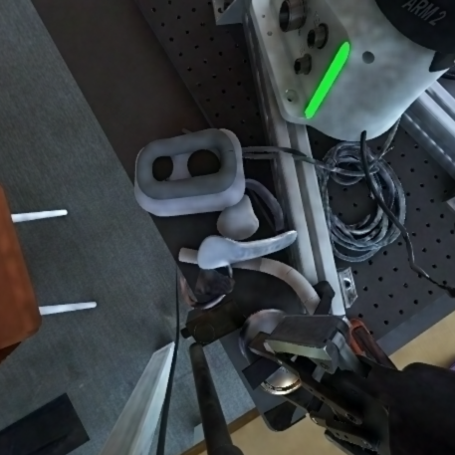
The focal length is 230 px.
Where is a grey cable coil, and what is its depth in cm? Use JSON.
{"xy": [347, 146], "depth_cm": 29.8}
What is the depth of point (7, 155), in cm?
110.6
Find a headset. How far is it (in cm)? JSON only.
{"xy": [202, 161], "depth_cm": 23.2}
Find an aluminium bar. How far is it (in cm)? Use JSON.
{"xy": [438, 107], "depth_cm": 28.3}
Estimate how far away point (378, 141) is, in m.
0.321
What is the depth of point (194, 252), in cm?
28.6
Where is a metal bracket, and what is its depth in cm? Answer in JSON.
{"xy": [346, 275], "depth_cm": 29.4}
